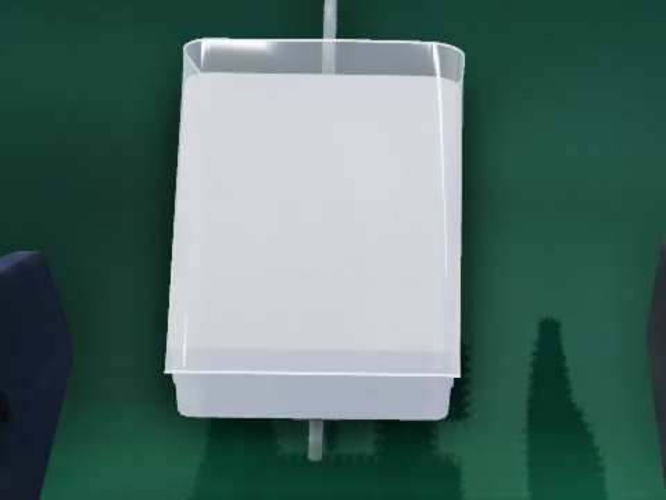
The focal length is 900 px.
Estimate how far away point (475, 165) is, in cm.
14.4
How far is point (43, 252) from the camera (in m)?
0.142
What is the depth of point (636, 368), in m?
0.140
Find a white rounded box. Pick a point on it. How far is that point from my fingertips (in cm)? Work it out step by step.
Where the fingertips would meet: at (353, 295), depth ≈ 9.5 cm
White rounded box: at (304, 200), depth ≈ 12.3 cm
Forward = object depth - fingertip depth = 12.3 - 9.5 = 2.8 cm
Right of the fingertips ≈ -1.0 cm
Down from the fingertips ≈ -1.2 cm
Straight-line distance = √(forward² + right² + down²) = √(2.8² + (-1.0)² + (-1.2)²) = 3.2 cm
